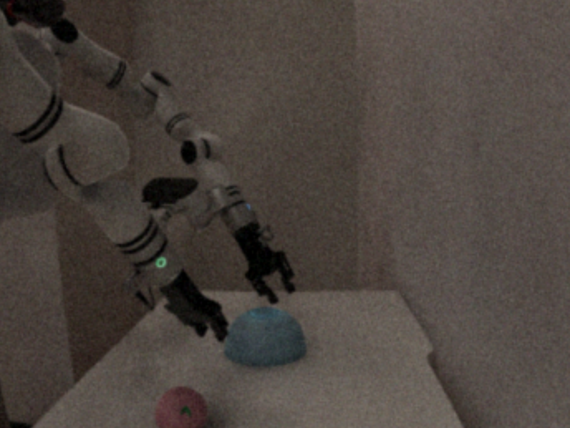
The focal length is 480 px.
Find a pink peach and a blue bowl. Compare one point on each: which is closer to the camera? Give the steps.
Pink peach: pixel (189, 412), depth ≈ 55.6 cm
Blue bowl: pixel (280, 335), depth ≈ 79.9 cm
Compare the depths: 55.6 < 79.9
Answer: pink peach
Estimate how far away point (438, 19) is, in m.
0.75
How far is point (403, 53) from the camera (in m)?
1.08
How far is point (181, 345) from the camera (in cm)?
88.6
